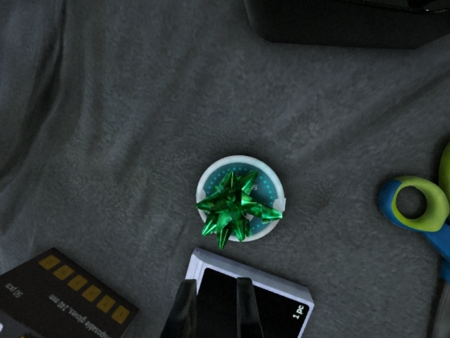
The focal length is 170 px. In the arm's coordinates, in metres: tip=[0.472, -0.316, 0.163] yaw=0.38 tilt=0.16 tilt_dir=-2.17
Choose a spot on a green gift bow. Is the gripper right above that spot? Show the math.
Green gift bow: pixel (222, 211)
Going straight down, the gripper lands at: (233, 223)
Offset right in the image ≈ -0.006 m
Offset up in the image ≈ 0.023 m
Image right, in the arm's axes = (cos(yaw), sin(yaw)) = (cos(0.38), sin(0.38)) = (0.929, 0.371)
Image up, in the arm's axes = (-sin(yaw), cos(yaw)) = (-0.371, 0.929)
Move = offset right × image right + offset up × image up = -0.006 × (0.929, 0.371) + 0.023 × (-0.371, 0.929) = (-0.014, 0.019) m
New position = tip + move = (0.472, -0.316) + (-0.014, 0.019) = (0.458, -0.297) m
Length of the move = √((-0.014)² + 0.019²) = 0.024 m
Lined up (within 0.02 m)? 0.024 ≥ 0.02, so no
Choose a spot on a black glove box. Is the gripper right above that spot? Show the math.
Black glove box: pixel (17, 313)
Going straight down, the gripper lands at: (233, 223)
Offset right in the image ≈ -0.188 m
Offset up in the image ≈ -0.080 m
Image right, in the arm's axes = (cos(yaw), sin(yaw)) = (cos(0.38), sin(0.38)) = (0.929, 0.371)
Image up, in the arm's axes = (-sin(yaw), cos(yaw)) = (-0.371, 0.929)
Move = offset right × image right + offset up × image up = -0.188 × (0.929, 0.371) + (-0.080) × (-0.371, 0.929) = (-0.145, -0.144) m
New position = tip + move = (0.472, -0.316) + (-0.145, -0.144) = (0.327, -0.460) m
Length of the move = √((-0.145)² + (-0.144)²) = 0.204 m
Lined up (within 0.02 m)? 0.204 ≥ 0.02, so no
